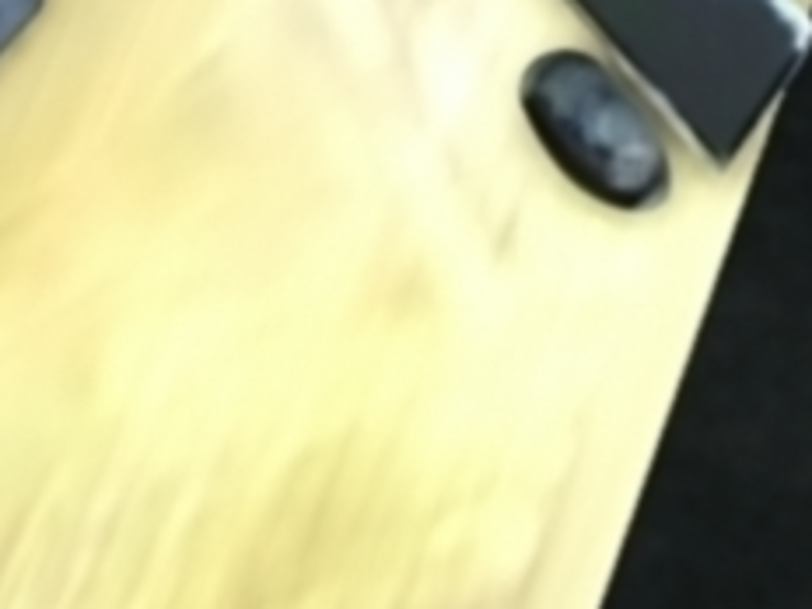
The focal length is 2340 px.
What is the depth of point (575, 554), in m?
1.226
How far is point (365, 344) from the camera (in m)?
1.248
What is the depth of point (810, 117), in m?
2.086
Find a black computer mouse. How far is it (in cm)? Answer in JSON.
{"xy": [558, 106], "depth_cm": 126.5}
